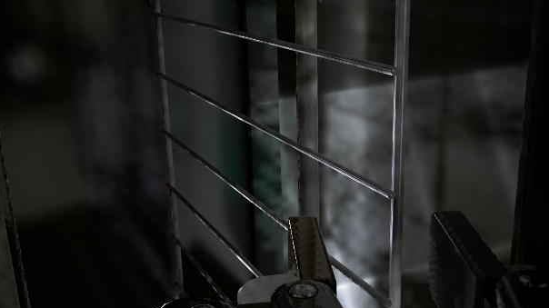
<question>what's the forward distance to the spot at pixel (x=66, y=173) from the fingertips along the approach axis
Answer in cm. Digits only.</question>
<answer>15.4</answer>
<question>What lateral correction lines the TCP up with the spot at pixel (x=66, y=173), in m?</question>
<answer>left: 0.117</answer>
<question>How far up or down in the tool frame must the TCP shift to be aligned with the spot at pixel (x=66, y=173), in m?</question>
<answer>down: 0.033</answer>
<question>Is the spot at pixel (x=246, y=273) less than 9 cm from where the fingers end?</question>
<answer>no</answer>
